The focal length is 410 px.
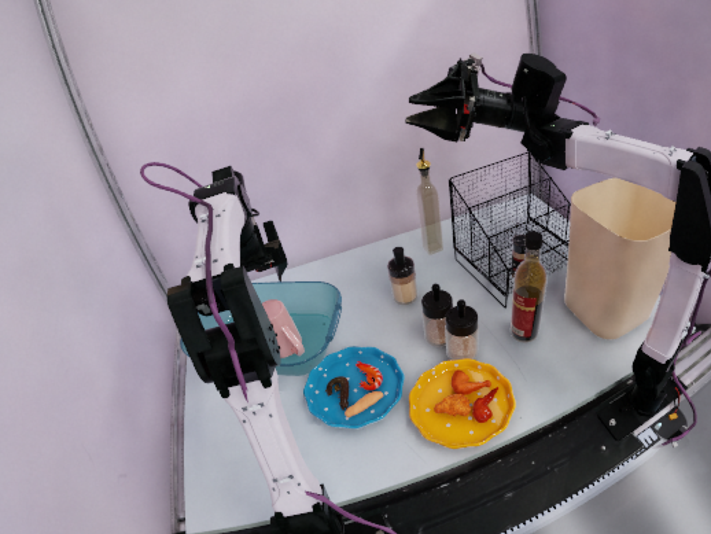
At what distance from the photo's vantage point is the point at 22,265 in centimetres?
48.8

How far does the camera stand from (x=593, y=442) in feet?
1.90

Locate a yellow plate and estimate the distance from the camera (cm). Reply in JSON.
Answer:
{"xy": [427, 390], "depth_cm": 74.4}

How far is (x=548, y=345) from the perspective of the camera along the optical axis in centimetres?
76.9

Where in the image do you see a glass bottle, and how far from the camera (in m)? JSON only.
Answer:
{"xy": [430, 217], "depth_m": 1.018}

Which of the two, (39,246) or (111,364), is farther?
(111,364)

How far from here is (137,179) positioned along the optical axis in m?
0.92

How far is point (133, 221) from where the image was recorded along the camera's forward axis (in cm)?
96.5

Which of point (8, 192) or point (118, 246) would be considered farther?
point (118, 246)

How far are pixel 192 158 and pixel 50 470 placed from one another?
0.76m

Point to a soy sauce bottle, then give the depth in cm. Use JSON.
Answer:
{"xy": [533, 280], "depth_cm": 69.1}

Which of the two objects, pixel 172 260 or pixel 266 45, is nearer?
pixel 266 45

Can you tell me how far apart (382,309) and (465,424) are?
1.201 feet

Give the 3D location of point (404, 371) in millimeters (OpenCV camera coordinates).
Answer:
(98, 210, 803)

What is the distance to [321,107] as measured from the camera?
0.95 m

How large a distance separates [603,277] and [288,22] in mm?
860

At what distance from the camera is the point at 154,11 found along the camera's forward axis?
71.4cm

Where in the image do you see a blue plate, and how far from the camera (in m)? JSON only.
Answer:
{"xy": [316, 401], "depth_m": 0.773}

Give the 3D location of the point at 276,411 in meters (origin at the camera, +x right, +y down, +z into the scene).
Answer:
(-0.090, 0.166, 0.446)

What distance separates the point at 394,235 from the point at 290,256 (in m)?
0.32

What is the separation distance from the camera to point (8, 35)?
0.49 m
